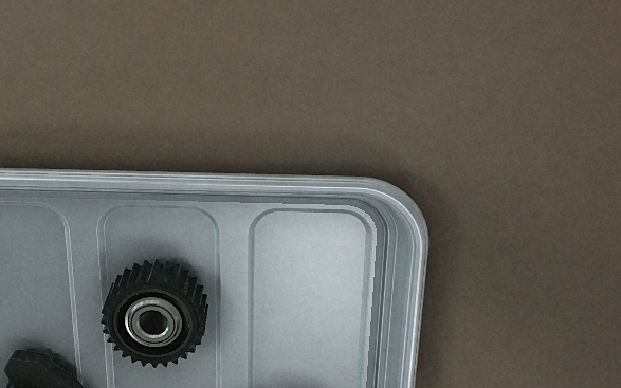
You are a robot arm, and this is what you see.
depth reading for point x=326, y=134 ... 23.2 cm
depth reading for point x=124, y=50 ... 22.2 cm
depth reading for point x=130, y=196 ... 23.5 cm
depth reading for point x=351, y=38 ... 22.2 cm
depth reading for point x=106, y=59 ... 22.3 cm
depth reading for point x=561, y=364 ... 26.0 cm
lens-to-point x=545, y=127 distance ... 23.2 cm
